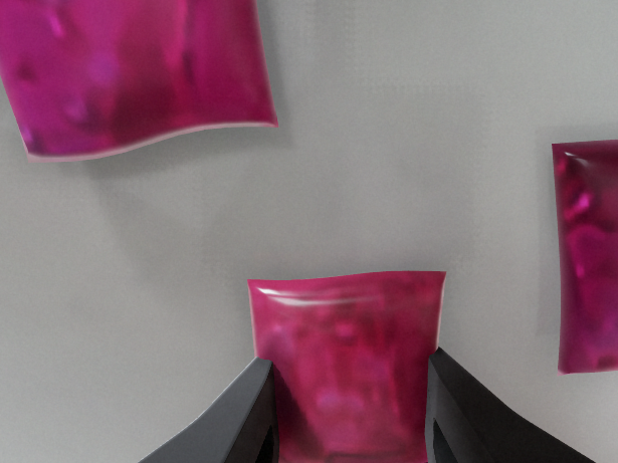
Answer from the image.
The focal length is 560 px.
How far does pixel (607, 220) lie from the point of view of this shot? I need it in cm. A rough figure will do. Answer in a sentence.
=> Looking through the camera, pixel (607, 220) is about 9 centimetres away.
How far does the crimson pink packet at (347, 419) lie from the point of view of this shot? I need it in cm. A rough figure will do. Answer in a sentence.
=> Looking through the camera, the crimson pink packet at (347, 419) is about 11 centimetres away.
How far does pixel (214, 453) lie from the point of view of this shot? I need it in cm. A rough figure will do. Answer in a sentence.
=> Looking through the camera, pixel (214, 453) is about 7 centimetres away.
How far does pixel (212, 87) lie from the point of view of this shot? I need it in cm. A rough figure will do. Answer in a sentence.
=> Looking through the camera, pixel (212, 87) is about 8 centimetres away.
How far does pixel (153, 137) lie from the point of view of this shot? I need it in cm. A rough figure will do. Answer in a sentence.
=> Looking through the camera, pixel (153, 137) is about 9 centimetres away.
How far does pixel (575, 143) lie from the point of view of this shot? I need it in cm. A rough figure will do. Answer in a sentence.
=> Looking through the camera, pixel (575, 143) is about 9 centimetres away.
